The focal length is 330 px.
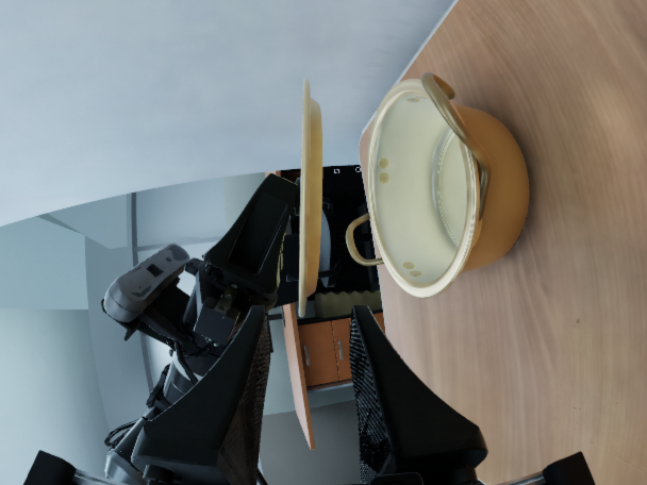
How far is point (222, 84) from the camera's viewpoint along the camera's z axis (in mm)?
325

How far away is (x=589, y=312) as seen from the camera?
0.494 feet

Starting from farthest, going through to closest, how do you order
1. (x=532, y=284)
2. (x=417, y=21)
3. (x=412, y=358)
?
(x=412, y=358), (x=417, y=21), (x=532, y=284)

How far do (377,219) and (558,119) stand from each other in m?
0.188

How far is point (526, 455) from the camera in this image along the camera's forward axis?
18.9 cm

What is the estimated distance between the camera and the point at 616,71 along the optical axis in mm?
109

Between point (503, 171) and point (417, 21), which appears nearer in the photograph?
point (503, 171)

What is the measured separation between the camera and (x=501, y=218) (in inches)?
7.37

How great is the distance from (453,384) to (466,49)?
12.78 inches

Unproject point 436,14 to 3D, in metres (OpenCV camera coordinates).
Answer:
(0.108, -0.217, 0.245)

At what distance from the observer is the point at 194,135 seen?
428 millimetres

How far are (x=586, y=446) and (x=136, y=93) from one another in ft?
1.669

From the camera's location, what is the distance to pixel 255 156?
0.543m

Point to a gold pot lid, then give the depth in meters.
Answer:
(311, 247), 0.172 meters

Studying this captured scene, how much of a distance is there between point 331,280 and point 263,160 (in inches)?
60.70

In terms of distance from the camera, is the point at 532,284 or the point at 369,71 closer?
the point at 532,284

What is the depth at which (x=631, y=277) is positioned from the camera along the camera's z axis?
12.1 cm

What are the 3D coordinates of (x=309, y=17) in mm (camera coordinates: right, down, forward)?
(-11, -201, 245)
